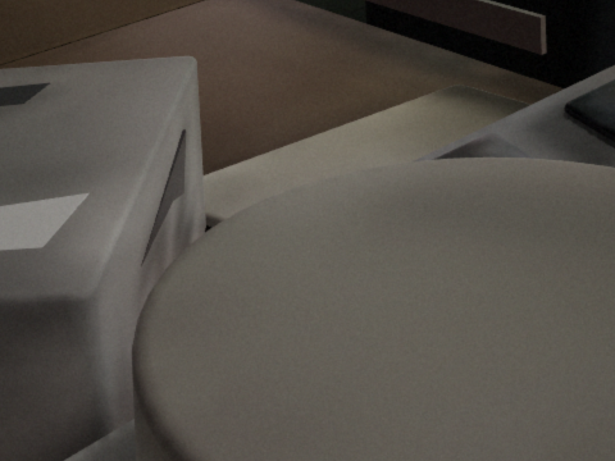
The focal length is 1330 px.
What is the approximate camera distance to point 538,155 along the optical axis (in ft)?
0.881

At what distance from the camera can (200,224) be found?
27.8 centimetres

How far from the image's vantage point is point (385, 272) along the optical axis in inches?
6.67

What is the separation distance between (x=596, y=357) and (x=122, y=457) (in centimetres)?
6.8

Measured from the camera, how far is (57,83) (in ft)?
0.844

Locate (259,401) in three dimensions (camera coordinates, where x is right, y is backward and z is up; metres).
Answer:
(-0.005, -0.146, -0.019)

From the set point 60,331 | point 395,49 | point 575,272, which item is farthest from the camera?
point 395,49

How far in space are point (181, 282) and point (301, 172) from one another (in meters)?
0.134

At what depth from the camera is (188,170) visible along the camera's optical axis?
0.857ft

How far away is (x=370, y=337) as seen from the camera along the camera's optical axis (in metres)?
0.156

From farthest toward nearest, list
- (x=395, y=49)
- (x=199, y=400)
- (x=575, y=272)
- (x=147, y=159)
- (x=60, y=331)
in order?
(x=395, y=49)
(x=147, y=159)
(x=60, y=331)
(x=575, y=272)
(x=199, y=400)

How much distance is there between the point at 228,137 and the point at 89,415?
0.140 m

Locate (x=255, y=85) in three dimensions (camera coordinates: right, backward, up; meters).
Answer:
(-0.014, -0.357, 0.039)

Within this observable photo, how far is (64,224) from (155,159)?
28 millimetres

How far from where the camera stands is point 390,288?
0.544ft

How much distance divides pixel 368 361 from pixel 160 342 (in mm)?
25

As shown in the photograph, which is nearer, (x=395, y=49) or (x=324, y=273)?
(x=324, y=273)

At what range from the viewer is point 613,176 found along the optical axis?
191mm

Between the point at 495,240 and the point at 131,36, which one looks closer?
the point at 495,240

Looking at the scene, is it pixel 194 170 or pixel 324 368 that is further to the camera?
pixel 194 170

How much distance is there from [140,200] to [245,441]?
0.085 metres

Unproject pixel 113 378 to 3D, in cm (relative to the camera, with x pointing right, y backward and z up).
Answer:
(-3.0, -20.3, -2.2)

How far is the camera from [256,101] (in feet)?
1.138
